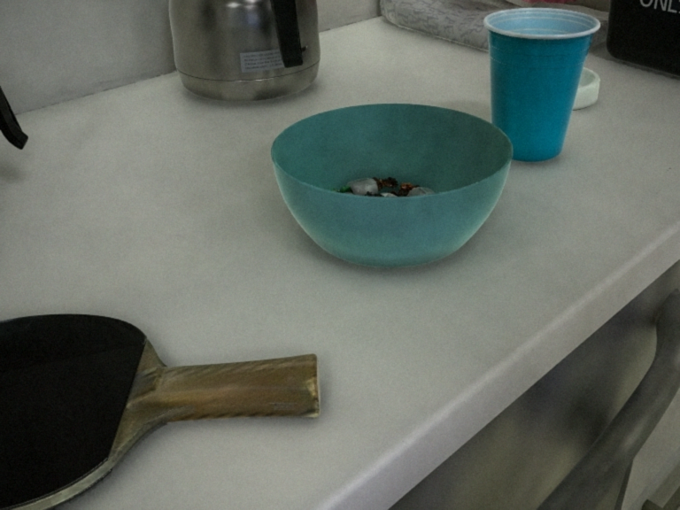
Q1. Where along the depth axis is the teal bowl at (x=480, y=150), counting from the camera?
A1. Roughly 55.0 centimetres from the viewpoint.

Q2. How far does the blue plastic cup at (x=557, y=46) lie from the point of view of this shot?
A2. It's about 56.8 centimetres away.

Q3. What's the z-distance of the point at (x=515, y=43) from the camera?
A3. It's roughly 57.7 centimetres from the lens.

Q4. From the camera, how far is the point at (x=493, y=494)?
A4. Roughly 48.0 centimetres from the viewpoint.

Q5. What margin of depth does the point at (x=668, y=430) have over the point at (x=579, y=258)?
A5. Looks like 32.1 centimetres.

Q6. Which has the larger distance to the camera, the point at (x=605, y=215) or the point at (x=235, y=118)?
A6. Looks like the point at (x=235, y=118).

